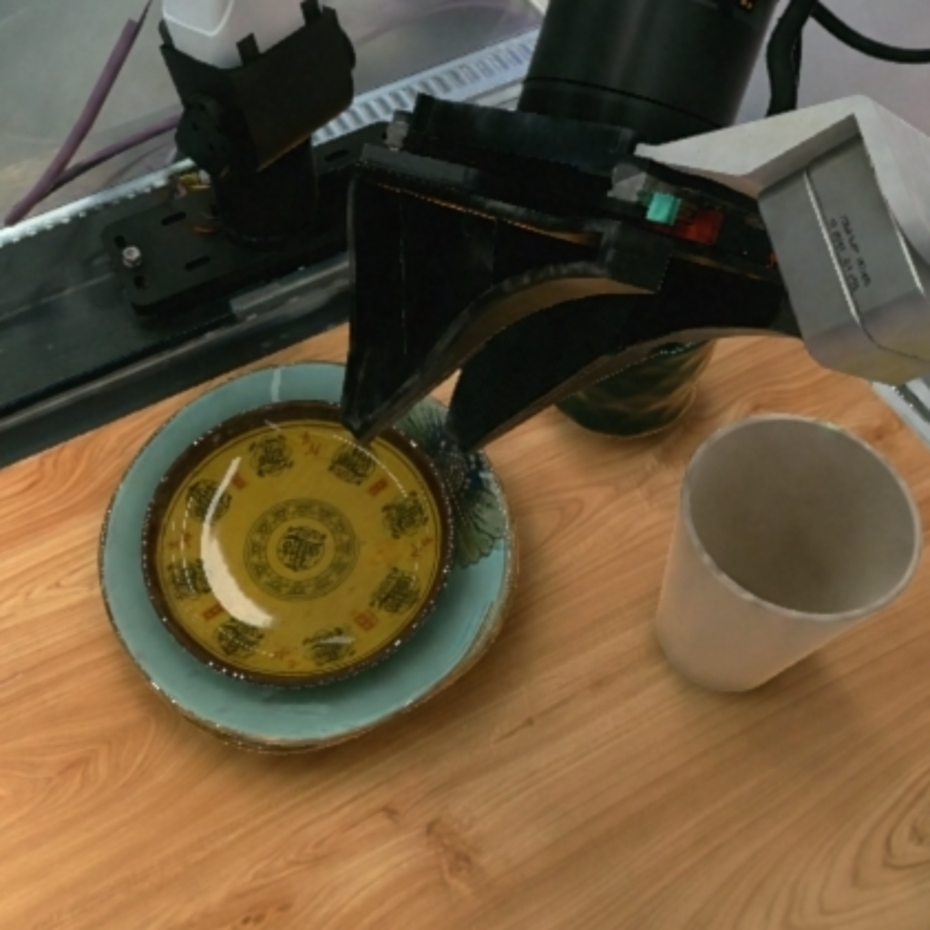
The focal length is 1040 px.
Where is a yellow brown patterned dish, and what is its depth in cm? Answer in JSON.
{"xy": [363, 566], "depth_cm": 50.2}
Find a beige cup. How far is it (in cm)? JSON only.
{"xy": [842, 515], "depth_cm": 43.3}
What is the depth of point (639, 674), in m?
0.493
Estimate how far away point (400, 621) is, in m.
0.479
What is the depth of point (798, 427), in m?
0.417
